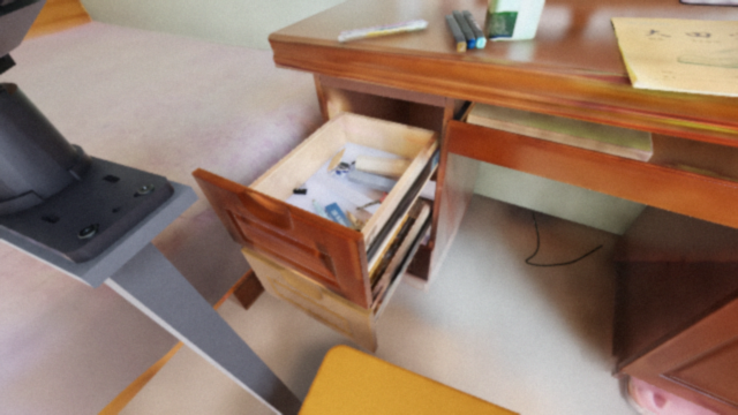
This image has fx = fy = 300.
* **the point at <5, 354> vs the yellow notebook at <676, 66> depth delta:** 146 mm
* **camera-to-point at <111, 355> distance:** 606 mm
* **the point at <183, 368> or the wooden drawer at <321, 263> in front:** the wooden drawer at <321, 263>
